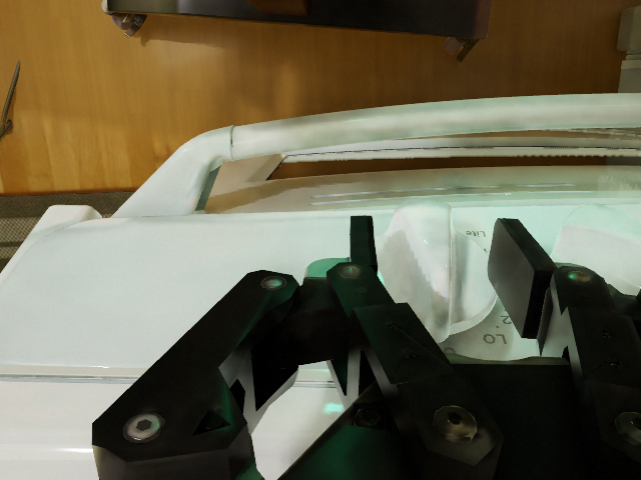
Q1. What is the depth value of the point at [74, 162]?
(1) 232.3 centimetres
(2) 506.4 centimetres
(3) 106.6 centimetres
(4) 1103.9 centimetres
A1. (3)

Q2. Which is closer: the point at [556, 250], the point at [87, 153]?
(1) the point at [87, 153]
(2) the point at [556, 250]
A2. (2)

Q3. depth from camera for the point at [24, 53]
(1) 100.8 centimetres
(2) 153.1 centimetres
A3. (1)

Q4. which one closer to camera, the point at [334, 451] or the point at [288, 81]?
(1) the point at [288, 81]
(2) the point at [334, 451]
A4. (2)

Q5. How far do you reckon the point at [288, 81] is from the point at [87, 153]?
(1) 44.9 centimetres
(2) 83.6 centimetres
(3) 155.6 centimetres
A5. (1)

